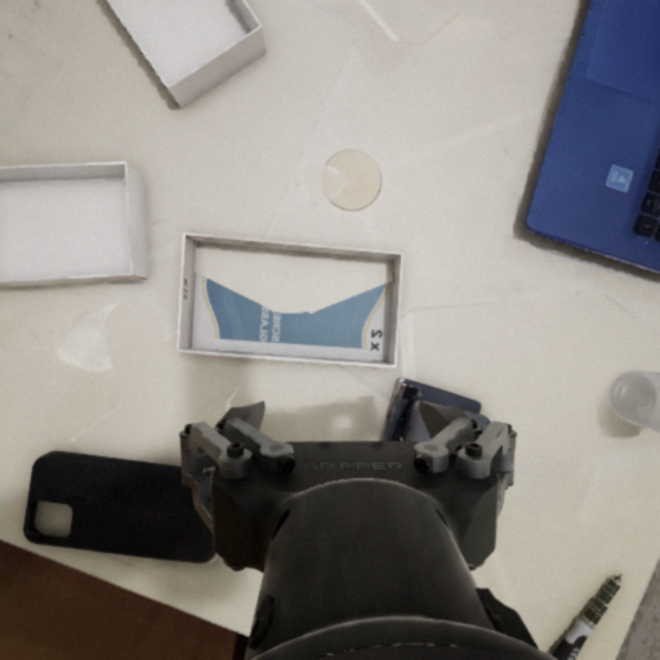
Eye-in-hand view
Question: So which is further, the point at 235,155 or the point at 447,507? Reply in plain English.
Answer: The point at 235,155, by depth.

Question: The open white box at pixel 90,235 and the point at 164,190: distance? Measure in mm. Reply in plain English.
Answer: It's about 69 millimetres.

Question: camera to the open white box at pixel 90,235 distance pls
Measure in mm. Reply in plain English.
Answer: It's 290 millimetres away.

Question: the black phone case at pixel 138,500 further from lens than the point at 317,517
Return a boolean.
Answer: True

